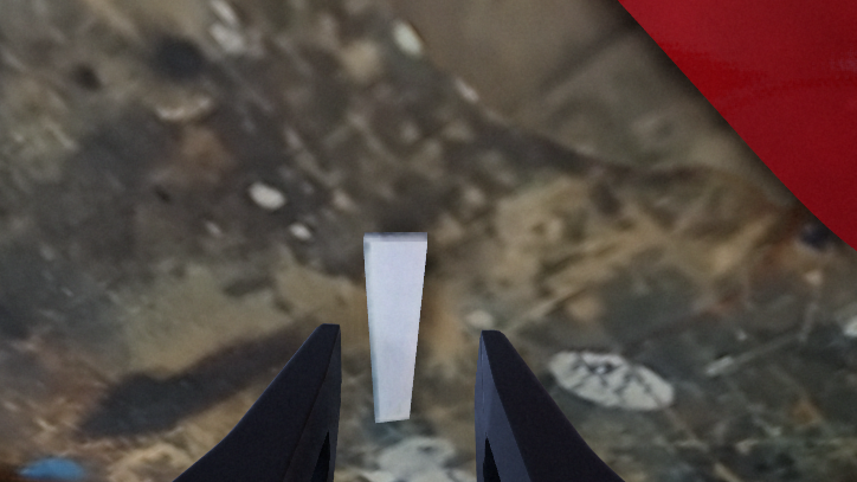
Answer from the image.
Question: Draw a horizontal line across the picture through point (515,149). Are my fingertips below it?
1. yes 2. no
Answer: 1. yes

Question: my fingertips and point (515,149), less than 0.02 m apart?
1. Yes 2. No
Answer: 2. No

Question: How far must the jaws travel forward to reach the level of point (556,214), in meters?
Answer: 0.008 m

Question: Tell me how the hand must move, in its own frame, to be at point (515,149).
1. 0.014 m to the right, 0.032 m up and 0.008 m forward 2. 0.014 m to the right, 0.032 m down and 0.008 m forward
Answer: 1. 0.014 m to the right, 0.032 m up and 0.008 m forward

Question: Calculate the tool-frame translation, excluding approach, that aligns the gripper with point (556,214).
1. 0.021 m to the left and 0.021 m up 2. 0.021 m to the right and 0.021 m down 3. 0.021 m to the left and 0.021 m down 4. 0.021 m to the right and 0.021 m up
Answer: 4. 0.021 m to the right and 0.021 m up

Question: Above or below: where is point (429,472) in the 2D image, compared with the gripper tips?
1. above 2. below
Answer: 2. below

